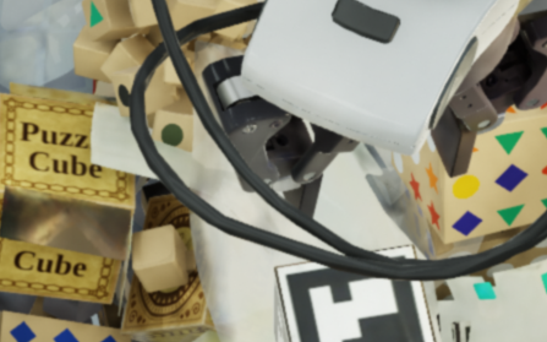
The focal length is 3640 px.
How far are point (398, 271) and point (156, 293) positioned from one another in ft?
1.23

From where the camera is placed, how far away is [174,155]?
1.49 meters

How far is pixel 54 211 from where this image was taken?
1.48 m

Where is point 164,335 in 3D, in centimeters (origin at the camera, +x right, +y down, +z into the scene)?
(-4.5, 6.8, 150.1)

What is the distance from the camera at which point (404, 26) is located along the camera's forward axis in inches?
45.97

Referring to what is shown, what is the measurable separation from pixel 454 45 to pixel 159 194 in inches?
15.44

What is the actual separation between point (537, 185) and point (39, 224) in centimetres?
20.1

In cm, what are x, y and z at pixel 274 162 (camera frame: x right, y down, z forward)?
(0.0, -0.3, 131.9)

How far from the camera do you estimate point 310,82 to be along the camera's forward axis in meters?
1.17

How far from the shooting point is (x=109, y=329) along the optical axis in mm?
1526

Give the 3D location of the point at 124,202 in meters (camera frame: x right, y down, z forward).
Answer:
(-0.061, 0.013, 1.483)

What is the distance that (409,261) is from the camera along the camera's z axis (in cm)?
114.1

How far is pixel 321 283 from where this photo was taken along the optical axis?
56.14 inches

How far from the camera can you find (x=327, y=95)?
116.4cm

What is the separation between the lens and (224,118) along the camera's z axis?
1.27 metres
